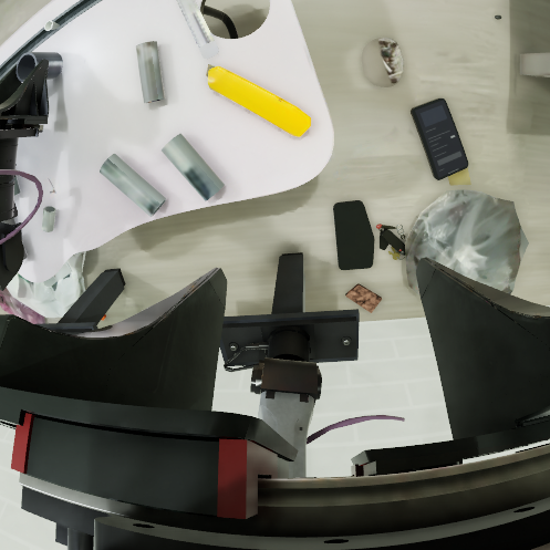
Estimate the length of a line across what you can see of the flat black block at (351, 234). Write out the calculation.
Real size ≈ 8.1 cm
Edge pixels: (335, 236), (372, 233)
Size in the image = √((372 − 335)² + (236 − 233)²) = 37 px
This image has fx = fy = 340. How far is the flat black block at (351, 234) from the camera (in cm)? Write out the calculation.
Distance = focal length × real size / size in the image = 340 × 8.1 / 37 = 74.4 cm
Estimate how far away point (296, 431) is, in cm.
34.7
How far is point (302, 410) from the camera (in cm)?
36.9
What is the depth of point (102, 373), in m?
0.062
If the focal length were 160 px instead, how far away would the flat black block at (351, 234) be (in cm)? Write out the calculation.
Distance = focal length × real size / size in the image = 160 × 8.1 / 37 = 35.0 cm
